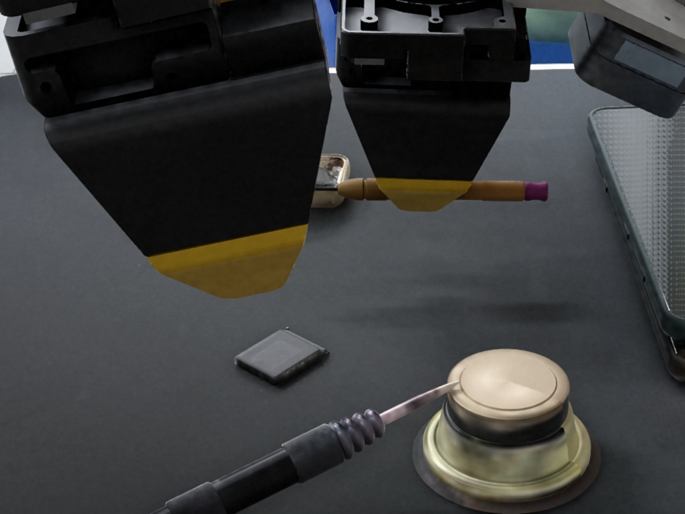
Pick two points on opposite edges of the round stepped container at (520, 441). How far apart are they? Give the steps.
True size ≈ 5.6 cm
Edges: (444, 400), (593, 480)
Size in the image = √((593 − 444)² + (480 − 400)²) = 169 px
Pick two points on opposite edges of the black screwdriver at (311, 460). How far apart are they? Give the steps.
True size ≈ 1.4 cm
Edges: (299, 435), (319, 475)
Size in the image = √((319 − 299)² + (475 − 435)²) = 45 px
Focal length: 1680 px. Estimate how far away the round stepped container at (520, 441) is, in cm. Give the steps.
Depth = focal length × true size / size in the image = 1680 × 5.6 / 169 = 55.7 cm
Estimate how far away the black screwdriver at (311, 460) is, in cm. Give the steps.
Depth = focal length × true size / size in the image = 1680 × 1.4 / 45 = 52.3 cm
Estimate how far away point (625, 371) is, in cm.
60.3
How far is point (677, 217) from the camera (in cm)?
66.0
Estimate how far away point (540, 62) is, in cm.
141.2
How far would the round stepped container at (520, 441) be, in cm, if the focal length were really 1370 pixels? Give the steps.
Depth = focal length × true size / size in the image = 1370 × 5.6 / 169 = 45.4 cm
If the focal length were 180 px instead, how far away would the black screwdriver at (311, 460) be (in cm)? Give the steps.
Depth = focal length × true size / size in the image = 180 × 1.4 / 45 = 5.6 cm
